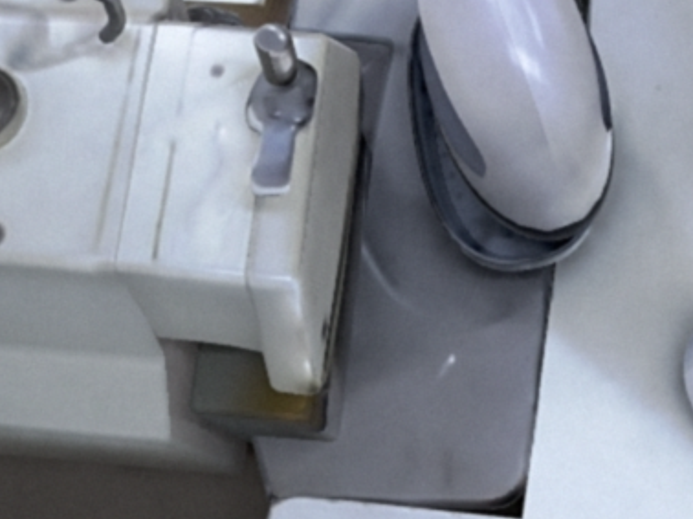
Now find how far pixel 536,142 is from the cream overlock sewing machine at 186,237. (Unit: metres) Digits only.
0.115

Camera distance of the cream overlock sewing machine at 186,237 (metres)? Digits only.
0.410

Pixel 536,142 nearer to the lens than pixel 442,248? Yes or no?
Yes

For this image, determine the depth of pixel 307,351. (Unit: metres) Digits only.
0.427

What's the distance from my viewpoint to pixel 110,276 (metres)? Digits only.
0.415

Tell me how far into the scene pixel 464,30 sits, measured from the camera. (Unit: metres) Digits only.
0.406

Give the 3D distance separating pixel 110,276 and pixel 442,248. (Unit: metres) Digits only.
0.148

Estimate the real-world distance between pixel 464,30 and pixel 528,343. (Unit: metres) Digits only.
0.140

